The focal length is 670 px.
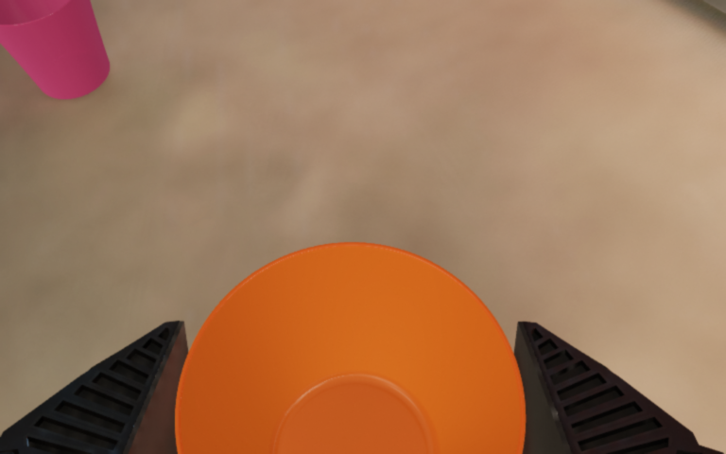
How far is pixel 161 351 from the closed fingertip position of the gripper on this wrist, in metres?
0.050

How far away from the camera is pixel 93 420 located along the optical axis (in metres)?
0.133

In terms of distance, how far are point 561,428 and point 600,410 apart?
10 mm

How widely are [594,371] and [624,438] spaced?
0.063 feet

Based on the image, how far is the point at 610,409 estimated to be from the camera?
134 millimetres

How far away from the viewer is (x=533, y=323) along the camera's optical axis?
16.0cm

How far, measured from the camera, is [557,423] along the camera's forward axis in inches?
5.16

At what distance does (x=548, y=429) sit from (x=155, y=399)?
8.1 cm

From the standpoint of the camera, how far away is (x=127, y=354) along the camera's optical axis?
15.0 cm

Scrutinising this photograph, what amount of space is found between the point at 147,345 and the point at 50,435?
0.031 m

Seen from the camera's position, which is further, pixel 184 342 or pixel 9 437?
pixel 184 342

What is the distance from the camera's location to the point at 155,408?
0.140 m

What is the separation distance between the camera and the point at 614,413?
0.443ft

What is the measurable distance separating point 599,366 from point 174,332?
9.6 centimetres

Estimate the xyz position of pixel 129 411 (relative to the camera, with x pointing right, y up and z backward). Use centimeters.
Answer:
(-4.7, -3.7, -13.6)

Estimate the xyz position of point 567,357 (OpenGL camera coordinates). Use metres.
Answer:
(0.046, -0.029, -0.151)

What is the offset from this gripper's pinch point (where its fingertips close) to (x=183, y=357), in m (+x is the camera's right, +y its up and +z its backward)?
(-0.040, -0.002, 0.016)

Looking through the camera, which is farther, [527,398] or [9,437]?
[527,398]

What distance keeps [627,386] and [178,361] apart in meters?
0.099

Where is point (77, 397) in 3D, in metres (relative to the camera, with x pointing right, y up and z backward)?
(-0.058, -0.035, -0.137)

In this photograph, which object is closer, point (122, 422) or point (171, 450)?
point (122, 422)

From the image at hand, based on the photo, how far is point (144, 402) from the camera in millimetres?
136

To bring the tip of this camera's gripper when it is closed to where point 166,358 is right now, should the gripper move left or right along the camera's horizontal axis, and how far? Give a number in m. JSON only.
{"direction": "left", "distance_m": 0.040}

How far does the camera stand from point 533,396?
147 millimetres
